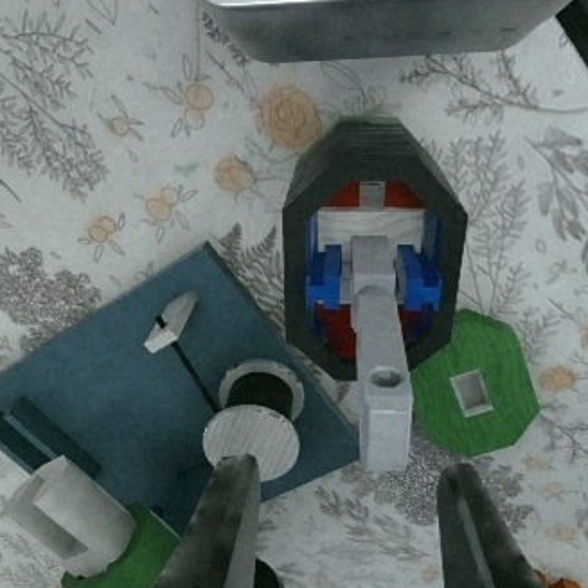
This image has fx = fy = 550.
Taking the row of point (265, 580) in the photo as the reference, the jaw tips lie above it.
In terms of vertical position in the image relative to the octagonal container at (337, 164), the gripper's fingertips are further down.
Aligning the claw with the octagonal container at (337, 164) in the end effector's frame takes 0.002 meters to the left and 0.054 meters up.
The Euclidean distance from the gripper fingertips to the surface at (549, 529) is 0.325 meters.
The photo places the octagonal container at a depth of 0.190 meters.
